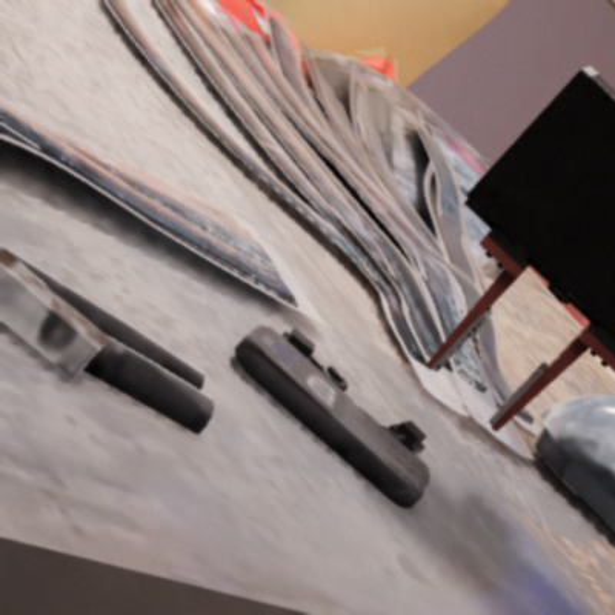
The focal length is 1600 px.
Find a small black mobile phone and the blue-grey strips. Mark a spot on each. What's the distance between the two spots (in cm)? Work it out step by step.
Small black mobile phone: pixel (274, 365), depth: about 74.5 cm
Blue-grey strips: pixel (263, 68), depth: about 139.0 cm
Gap in the image plane: about 25.3 cm
Depth gap = 139.0 - 74.5 = 64.5 cm
Total distance = sqrt(gap in the image plane^2 + depth gap^2) = sqrt(25.3^2 + 64.5^2) = 69.3 cm
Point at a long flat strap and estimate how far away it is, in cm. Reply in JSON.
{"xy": [171, 222], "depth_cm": 80.6}
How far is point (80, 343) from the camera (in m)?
0.60
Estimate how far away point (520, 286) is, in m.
1.55
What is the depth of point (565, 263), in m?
0.81
